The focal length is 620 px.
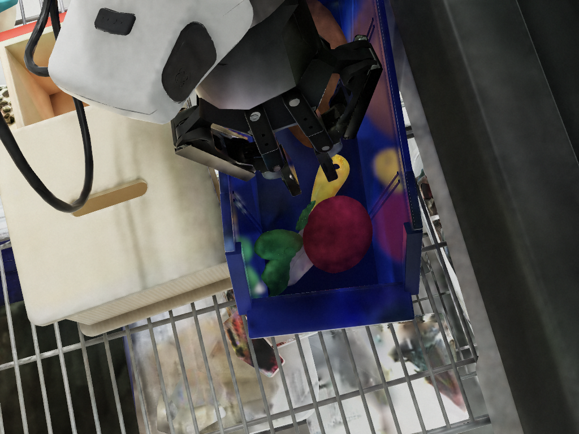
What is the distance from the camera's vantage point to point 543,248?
243mm

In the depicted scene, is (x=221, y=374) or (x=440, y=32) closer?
(x=440, y=32)

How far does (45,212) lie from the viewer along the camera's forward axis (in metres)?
0.454

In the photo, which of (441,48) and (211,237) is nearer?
(441,48)

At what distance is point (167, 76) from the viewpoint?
9.83 inches

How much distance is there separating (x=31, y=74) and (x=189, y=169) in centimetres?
20.2

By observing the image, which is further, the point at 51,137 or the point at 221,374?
the point at 221,374

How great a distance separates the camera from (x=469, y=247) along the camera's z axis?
0.926 feet

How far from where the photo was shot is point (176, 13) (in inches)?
9.74

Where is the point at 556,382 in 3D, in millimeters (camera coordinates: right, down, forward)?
(101, 63, 236)

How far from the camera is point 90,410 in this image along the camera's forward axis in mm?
863

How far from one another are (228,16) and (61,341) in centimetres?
74.2

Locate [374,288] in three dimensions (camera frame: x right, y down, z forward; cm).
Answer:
(6.2, 5.2, 45.5)

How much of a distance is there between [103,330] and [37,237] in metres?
0.119

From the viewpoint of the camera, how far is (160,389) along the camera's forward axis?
93.4cm

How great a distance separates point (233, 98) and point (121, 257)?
0.175 metres

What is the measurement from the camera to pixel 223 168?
0.400 meters

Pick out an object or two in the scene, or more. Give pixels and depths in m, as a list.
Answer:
- crimson toy (336, 244): 0.508 m
